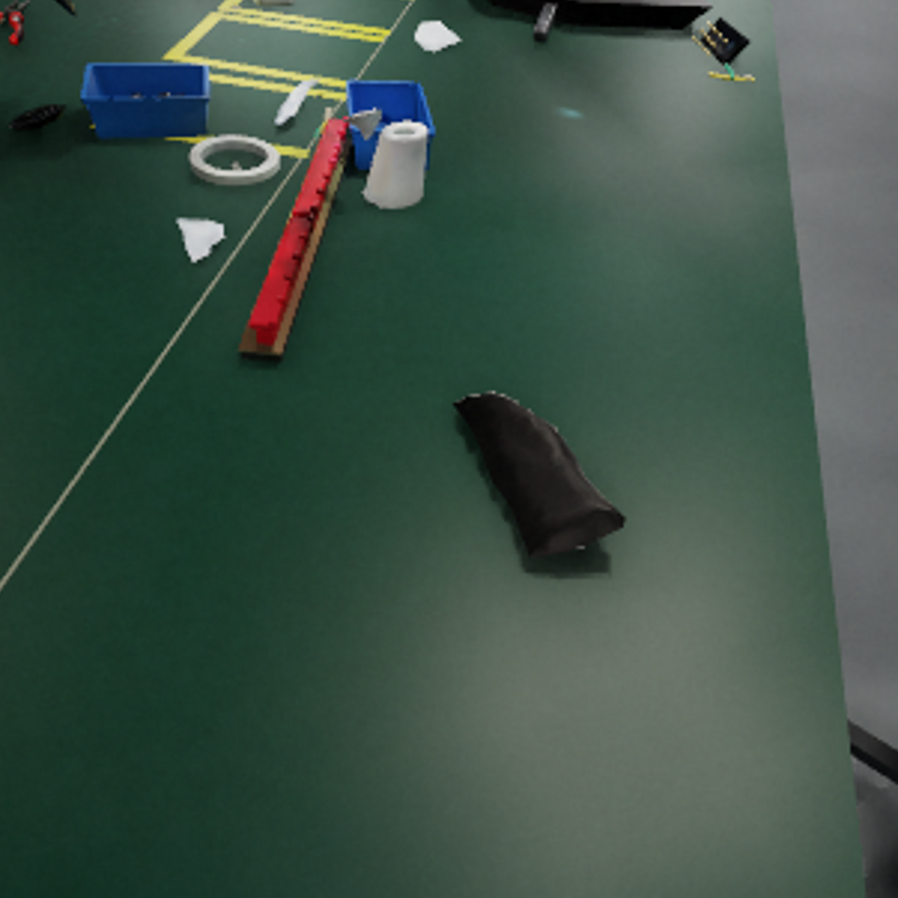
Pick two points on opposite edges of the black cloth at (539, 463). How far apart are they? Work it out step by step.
True span ≈ 6.8 cm
Edges: (495, 486), (569, 449)
Apparent span = √((569 - 495)² + (486 - 449)²) = 83 px
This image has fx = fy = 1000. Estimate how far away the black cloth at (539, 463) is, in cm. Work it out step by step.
Distance from the camera = focal length · true span / apparent span = 1000 · 6.8 / 83 = 81.9 cm
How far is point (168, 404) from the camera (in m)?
0.865
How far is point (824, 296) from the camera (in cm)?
250.9
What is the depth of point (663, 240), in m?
1.163
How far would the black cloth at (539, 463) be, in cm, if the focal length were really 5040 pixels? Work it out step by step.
Distance from the camera = focal length · true span / apparent span = 5040 · 6.8 / 83 = 412.9 cm
